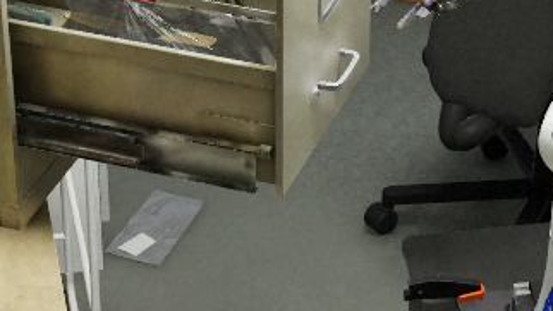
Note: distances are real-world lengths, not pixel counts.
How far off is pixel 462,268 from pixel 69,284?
1.40m.
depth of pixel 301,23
2.72m.
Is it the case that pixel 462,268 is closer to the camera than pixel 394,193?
Yes.
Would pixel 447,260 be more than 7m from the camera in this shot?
No.
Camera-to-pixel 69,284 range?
4.30m.
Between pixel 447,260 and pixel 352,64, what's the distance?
0.37m.
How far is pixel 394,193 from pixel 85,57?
1.76m.
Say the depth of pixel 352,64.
2.87m.
